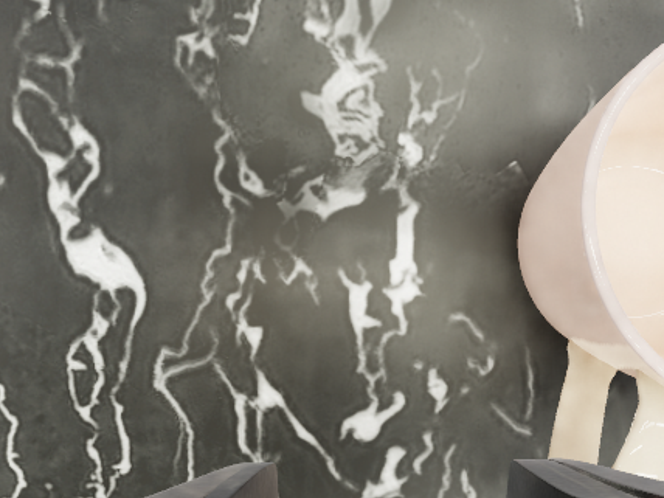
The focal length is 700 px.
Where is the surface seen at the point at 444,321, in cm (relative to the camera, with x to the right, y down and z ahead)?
(3.8, 2.5, 23.6)

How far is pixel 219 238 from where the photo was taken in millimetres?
238

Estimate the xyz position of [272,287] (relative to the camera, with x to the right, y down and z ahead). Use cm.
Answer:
(-2.0, 1.3, 23.7)

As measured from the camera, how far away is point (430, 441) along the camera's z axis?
0.23m

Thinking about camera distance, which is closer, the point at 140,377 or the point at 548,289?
the point at 548,289

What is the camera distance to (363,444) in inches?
9.18

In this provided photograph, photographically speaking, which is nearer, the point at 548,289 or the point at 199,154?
the point at 548,289

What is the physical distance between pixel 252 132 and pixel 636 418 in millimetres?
151

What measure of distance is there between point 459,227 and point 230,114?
0.287 feet

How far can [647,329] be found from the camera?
0.23 metres

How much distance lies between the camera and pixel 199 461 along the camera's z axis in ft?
0.76

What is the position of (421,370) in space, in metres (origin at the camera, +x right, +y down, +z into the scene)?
(0.030, 0.041, 0.235)

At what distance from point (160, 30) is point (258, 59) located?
3.5cm

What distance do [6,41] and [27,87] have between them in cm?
1.7

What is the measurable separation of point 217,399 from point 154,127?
94 mm

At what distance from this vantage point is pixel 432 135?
24.1 centimetres

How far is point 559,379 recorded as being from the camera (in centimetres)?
23.5

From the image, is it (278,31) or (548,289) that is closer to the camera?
(548,289)

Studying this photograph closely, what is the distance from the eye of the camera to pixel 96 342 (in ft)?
0.77

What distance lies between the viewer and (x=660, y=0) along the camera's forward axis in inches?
9.66

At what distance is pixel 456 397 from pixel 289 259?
0.240ft
